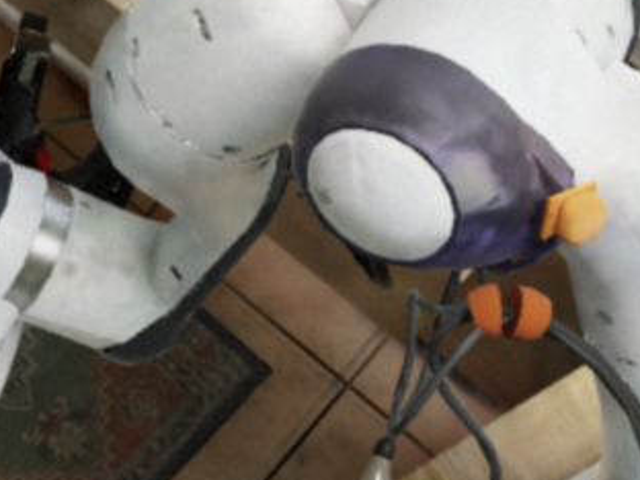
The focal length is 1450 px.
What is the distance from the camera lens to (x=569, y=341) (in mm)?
586

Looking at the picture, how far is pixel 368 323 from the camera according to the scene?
1954 millimetres

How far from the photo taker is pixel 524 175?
604 millimetres

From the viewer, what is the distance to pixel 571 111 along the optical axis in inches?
24.76

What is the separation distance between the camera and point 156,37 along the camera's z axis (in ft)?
2.32

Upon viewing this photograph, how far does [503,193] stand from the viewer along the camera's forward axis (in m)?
0.60

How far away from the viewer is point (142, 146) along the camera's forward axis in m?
0.74

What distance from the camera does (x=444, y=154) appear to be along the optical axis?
1.937 ft

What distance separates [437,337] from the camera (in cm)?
58.6
